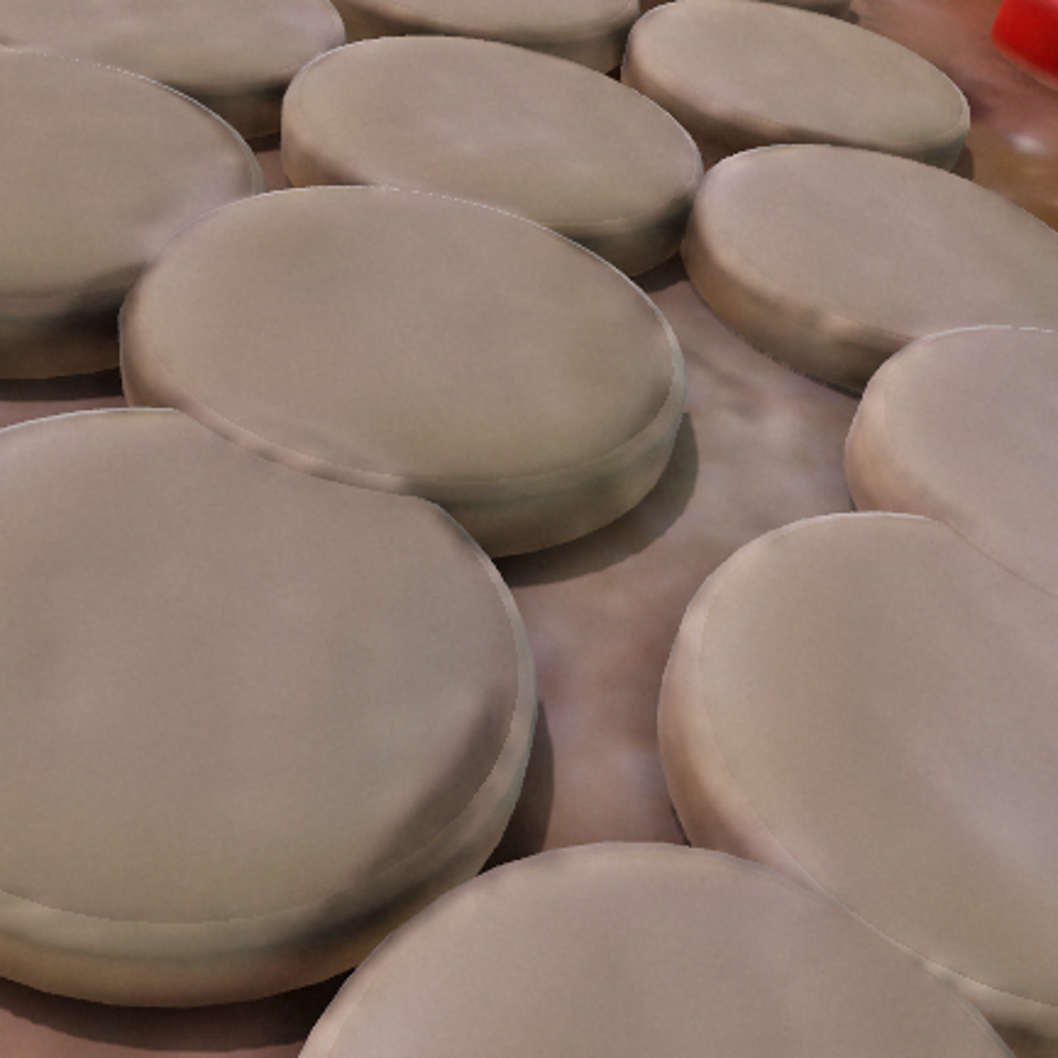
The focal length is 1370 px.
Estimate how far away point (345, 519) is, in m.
0.154
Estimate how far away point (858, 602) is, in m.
0.160
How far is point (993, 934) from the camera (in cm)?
12.8
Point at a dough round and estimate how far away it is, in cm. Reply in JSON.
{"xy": [805, 272], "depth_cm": 21.8}
